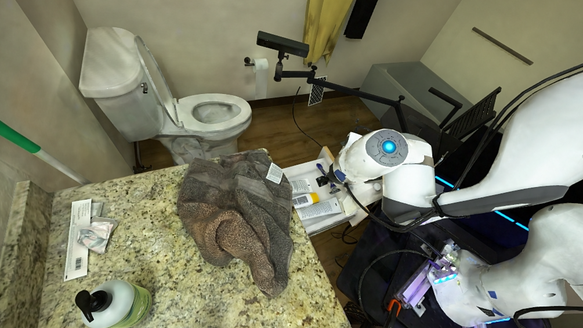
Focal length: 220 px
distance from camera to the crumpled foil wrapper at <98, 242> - 47.8 centimetres
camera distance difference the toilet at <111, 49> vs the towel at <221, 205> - 37.2 centimetres
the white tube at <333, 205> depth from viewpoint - 78.6 centimetres
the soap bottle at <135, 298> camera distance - 37.1 centimetres
